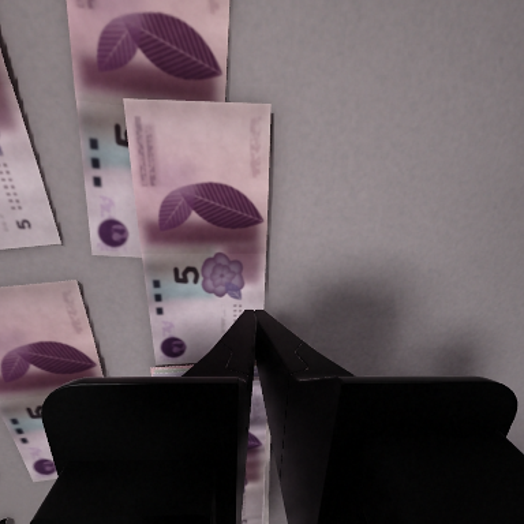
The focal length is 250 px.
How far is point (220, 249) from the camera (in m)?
0.126
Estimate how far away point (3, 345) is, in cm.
13.4
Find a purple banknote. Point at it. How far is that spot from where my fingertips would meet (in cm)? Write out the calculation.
Where the fingertips would meet: pixel (253, 321), depth ≈ 11.1 cm
Purple banknote: pixel (187, 142), depth ≈ 11.0 cm
Ahead = object depth − fingertip depth = 11.0 − 11.1 = -0.1 cm
Right of the fingertips ≈ -2.9 cm
Down from the fingertips ≈ -8.0 cm
Distance = √(ahead² + right² + down²) = √((-0.1)² + (-2.9)² + (-8.0)²) = 8.5 cm
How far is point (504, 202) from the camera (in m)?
0.137
